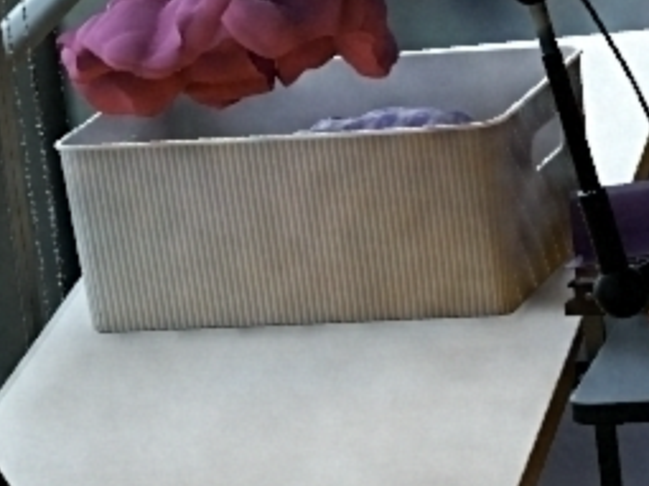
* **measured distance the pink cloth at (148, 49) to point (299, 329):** 1.2 feet
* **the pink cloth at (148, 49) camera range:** 13.8 feet
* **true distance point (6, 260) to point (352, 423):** 2.0 feet
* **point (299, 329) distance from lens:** 14.8 feet
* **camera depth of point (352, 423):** 13.8 feet
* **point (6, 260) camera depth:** 15.5 feet
